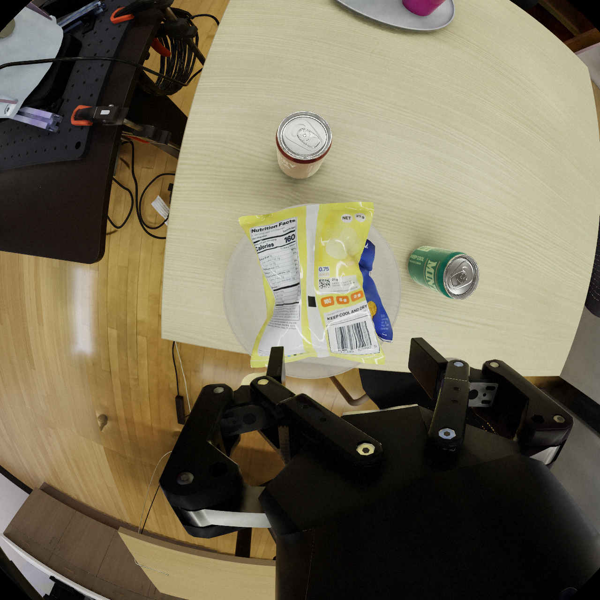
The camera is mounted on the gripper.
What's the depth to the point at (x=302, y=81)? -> 0.307 m
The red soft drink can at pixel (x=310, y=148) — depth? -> 0.244 m
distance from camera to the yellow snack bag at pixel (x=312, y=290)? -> 0.241 m
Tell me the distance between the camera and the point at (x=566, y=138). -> 0.327 m
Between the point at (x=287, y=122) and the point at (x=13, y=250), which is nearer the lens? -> The point at (x=287, y=122)
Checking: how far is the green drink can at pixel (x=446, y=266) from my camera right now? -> 0.278 m
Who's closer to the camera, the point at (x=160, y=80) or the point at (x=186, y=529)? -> The point at (x=186, y=529)
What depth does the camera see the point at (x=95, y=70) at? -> 0.217 m
